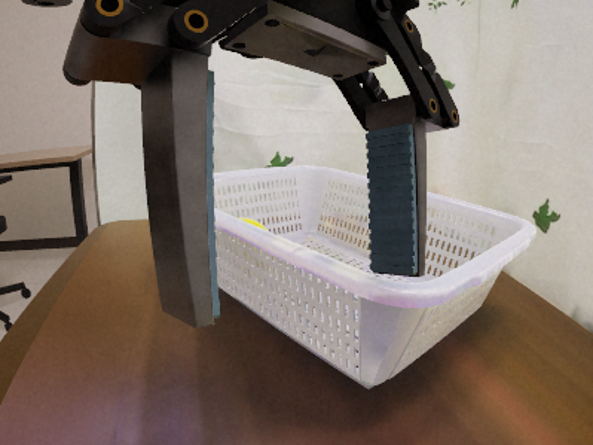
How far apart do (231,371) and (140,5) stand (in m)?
0.250

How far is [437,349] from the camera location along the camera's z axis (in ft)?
0.970

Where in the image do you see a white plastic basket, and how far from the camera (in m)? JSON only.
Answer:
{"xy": [416, 310], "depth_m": 0.201}

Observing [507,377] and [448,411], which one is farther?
[507,377]

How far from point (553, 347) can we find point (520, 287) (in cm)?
14.1

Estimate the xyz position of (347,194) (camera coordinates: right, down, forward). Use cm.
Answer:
(6.8, -3.8, 50.0)

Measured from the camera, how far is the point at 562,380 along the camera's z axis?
0.792 ft

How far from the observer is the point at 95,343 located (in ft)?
0.905

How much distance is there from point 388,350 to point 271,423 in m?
0.088

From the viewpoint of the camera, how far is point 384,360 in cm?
21.8

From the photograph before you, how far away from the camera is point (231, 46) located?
0.112 meters

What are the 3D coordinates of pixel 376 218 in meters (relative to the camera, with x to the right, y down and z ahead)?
(0.033, -0.002, 0.151)

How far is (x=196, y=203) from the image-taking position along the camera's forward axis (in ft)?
0.265

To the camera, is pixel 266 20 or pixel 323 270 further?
pixel 323 270

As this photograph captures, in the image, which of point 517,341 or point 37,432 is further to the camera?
point 517,341

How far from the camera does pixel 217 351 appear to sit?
0.283 meters

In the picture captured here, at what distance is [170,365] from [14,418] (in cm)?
12.9

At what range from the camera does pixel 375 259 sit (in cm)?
15.2
